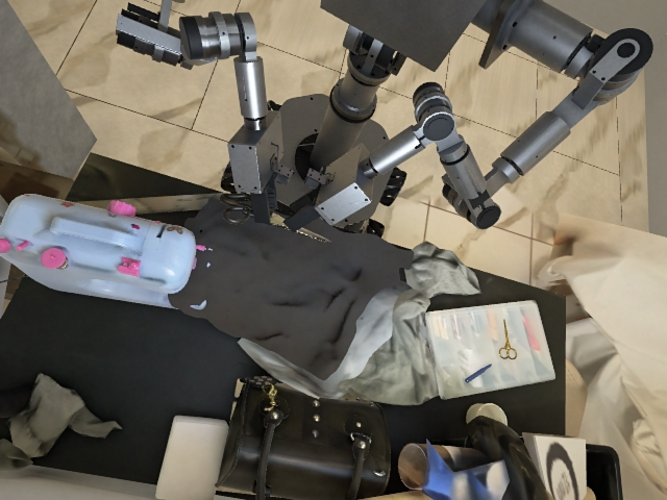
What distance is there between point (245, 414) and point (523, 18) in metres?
0.849

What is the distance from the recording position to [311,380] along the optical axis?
0.783 metres

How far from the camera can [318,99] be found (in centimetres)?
160.1

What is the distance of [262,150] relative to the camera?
23.58 inches

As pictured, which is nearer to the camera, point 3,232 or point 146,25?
point 3,232

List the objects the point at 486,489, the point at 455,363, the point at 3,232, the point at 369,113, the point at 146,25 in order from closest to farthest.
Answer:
the point at 3,232 → the point at 486,489 → the point at 146,25 → the point at 455,363 → the point at 369,113

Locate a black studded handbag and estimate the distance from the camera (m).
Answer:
[289, 431], 0.628 m

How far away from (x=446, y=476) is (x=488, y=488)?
0.310 ft

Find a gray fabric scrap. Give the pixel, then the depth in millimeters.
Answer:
(51, 414), 650 millimeters

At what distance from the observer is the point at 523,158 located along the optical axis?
759 millimetres

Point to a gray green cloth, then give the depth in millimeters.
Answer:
[412, 359], 817 millimeters

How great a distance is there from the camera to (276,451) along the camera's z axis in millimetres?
599

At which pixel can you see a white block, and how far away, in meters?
(195, 444), 0.673 meters

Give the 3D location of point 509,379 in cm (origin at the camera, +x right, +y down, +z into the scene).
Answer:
(39.6, 29.3, 86.7)

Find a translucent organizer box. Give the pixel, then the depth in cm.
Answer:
[458, 350], 85.7 cm

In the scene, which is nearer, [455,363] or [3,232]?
[3,232]

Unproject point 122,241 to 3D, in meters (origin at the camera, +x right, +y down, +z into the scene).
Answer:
(-0.296, -0.012, 0.539)

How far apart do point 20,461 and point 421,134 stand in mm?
842

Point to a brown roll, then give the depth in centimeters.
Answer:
(416,466), 63.4 centimeters

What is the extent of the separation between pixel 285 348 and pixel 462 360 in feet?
1.289

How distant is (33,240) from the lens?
53.1 cm

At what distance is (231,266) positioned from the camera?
76.8cm

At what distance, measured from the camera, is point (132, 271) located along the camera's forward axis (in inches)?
21.63
